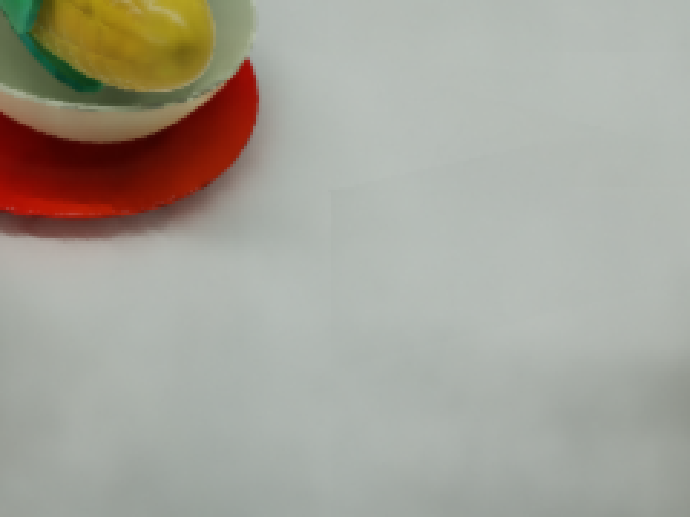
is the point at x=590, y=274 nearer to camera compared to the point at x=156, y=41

No

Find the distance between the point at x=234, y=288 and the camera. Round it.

0.20 m

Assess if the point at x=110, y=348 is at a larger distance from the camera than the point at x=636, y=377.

No

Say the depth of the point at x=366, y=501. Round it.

0.18 m

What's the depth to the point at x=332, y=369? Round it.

0.20 m

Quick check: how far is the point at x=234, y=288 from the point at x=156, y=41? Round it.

0.07 m

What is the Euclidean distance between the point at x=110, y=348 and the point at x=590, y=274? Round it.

0.15 m

